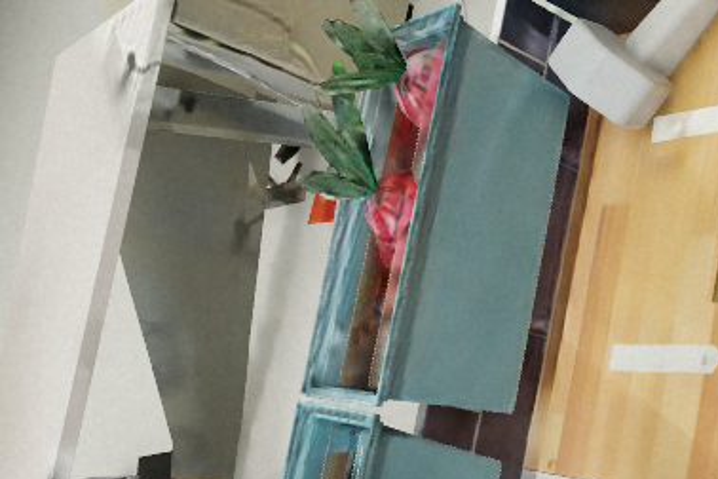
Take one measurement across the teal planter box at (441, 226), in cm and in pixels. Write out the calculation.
Real size ≈ 24.5 cm
Endpoints: (407, 400), (480, 33)
Size in the image = √((480 − 407)² + (400 − 33)²) = 374 px
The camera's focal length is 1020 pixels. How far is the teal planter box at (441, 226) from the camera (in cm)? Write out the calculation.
Depth = focal length × real size / size in the image = 1020 × 24.5 / 374 = 66.8 cm
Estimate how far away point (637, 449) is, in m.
0.682
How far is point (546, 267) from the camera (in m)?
0.771
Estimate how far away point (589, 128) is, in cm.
78.6
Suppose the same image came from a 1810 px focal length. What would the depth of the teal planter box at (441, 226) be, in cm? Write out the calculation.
Depth = focal length × real size / size in the image = 1810 × 24.5 / 374 = 118.6 cm
